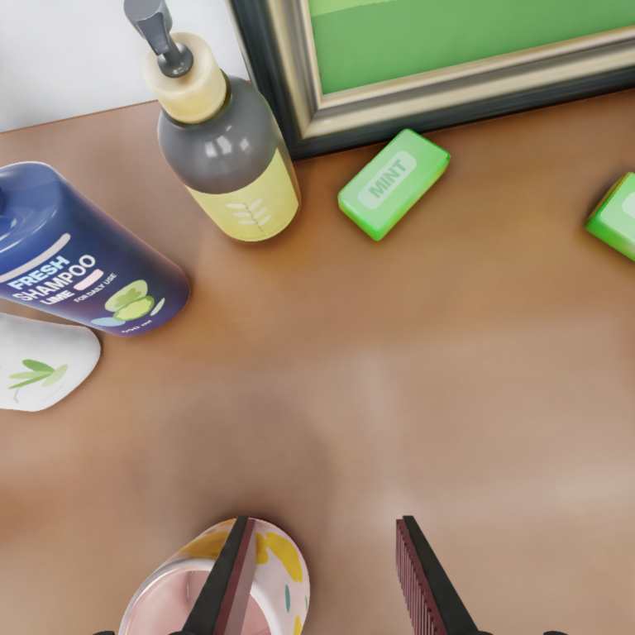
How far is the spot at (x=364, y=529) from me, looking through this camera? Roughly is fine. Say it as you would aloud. Thirty-five centimetres.
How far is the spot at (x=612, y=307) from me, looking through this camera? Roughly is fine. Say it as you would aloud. Thirty-six centimetres.
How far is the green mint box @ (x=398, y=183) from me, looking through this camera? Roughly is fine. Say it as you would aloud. Thirty-seven centimetres.
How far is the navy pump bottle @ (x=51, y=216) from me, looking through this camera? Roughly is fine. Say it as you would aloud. Twenty-three centimetres.
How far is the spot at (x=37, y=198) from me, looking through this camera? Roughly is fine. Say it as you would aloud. Twenty-three centimetres.
